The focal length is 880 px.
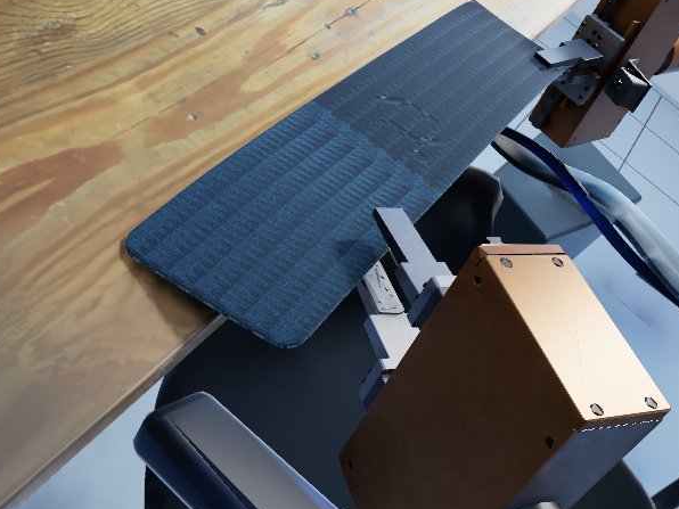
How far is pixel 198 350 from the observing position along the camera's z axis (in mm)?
726

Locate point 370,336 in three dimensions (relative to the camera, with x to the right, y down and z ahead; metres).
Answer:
(0.015, 0.040, 0.428)

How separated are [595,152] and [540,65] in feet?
3.349

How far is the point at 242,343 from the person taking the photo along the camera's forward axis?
741mm

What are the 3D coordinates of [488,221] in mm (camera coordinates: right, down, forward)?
(156, -35, 922)

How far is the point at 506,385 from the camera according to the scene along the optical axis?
12.88 inches

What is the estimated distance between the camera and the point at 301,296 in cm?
39.6

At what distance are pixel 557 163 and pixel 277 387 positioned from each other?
0.336 meters

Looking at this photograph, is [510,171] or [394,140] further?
[510,171]

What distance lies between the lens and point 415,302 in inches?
15.13

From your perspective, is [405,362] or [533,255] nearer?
[533,255]

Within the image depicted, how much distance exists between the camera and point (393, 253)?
0.419 metres

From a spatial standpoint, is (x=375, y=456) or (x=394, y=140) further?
(x=394, y=140)

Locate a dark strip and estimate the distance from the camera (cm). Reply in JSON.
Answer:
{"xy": [436, 103], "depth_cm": 56.8}

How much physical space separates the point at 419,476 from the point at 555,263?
10.8 centimetres

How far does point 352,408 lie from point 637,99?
0.346 meters

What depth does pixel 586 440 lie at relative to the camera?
0.306 m

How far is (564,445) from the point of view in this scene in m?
0.303
